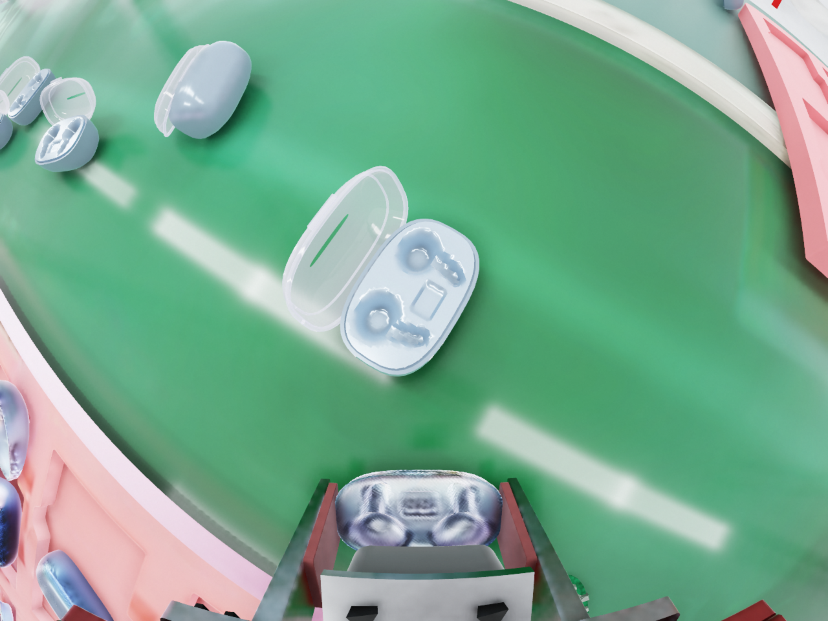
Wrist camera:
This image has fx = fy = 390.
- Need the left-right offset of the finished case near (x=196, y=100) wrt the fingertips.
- 0.119m to the left or so.
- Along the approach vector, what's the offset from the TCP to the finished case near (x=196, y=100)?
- Approx. 0.064m.
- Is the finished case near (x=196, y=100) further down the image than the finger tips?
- No.
